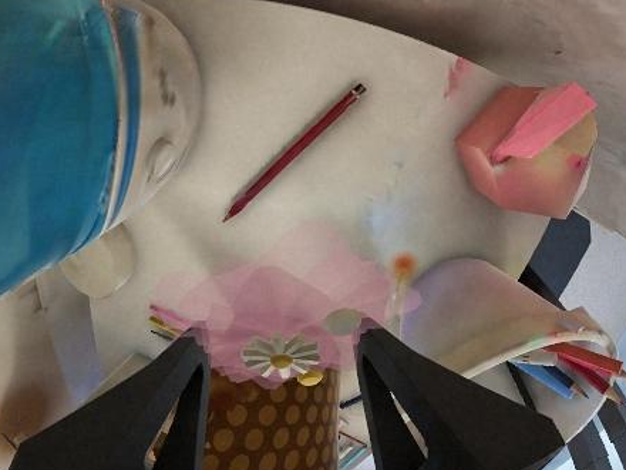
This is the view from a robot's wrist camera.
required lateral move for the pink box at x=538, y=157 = right
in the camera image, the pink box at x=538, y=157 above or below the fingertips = above
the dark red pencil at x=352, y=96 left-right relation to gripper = right
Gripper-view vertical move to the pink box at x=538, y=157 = up
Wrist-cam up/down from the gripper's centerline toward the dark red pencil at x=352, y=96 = up
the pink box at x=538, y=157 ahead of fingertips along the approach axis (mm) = 63
